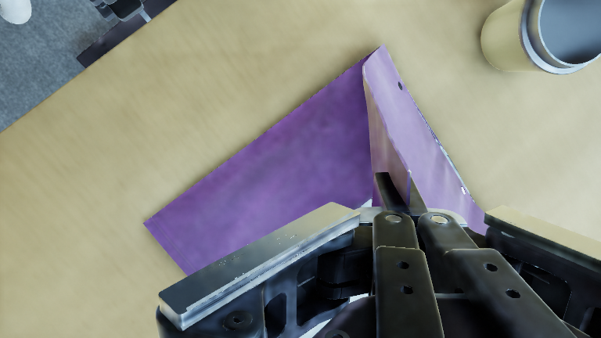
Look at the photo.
From the camera, how far is pixel (221, 35)?
A: 19.1 cm
B: 32.2 cm
-> B: 32.2 cm
If you measured from the camera, would pixel (420, 260) or pixel (222, 246) be closer?
A: pixel (222, 246)
B: pixel (420, 260)
-> B: pixel (420, 260)
Find the real distance, not the image one, between pixel (485, 329) and pixel (80, 264).
A: 66.8 cm
B: 15.4 cm
C: 32.1 cm
-> C: 32.1 cm
How far is pixel (278, 301) from me, looking through this camera?
A: 10.8 cm
B: 7.5 cm
-> A: 10.8 cm
Pixel (222, 246) and pixel (275, 7): distance?
A: 11.0 cm
B: 19.3 cm
-> B: 19.3 cm
Estimate depth: pixel (80, 264).
A: 96.8 cm
B: 32.6 cm
C: 56.2 cm
D: 19.0 cm
-> B: 32.6 cm
Which one is farther, camera-wise: pixel (275, 7) or pixel (485, 329)?
A: pixel (485, 329)
B: pixel (275, 7)
-> B: pixel (275, 7)
